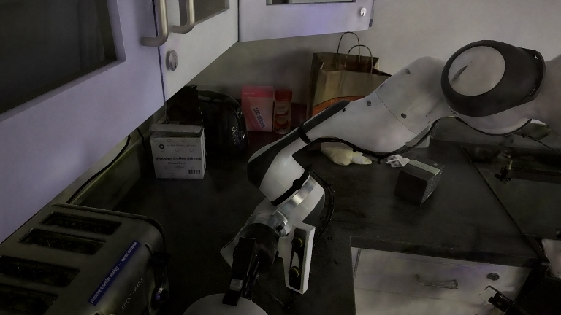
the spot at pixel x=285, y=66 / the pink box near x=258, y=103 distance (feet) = 0.6
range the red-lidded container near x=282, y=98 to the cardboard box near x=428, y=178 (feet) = 1.9
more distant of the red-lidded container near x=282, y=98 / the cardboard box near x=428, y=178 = red-lidded container
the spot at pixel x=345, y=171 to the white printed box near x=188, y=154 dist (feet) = 1.7
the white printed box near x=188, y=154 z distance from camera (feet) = 3.5
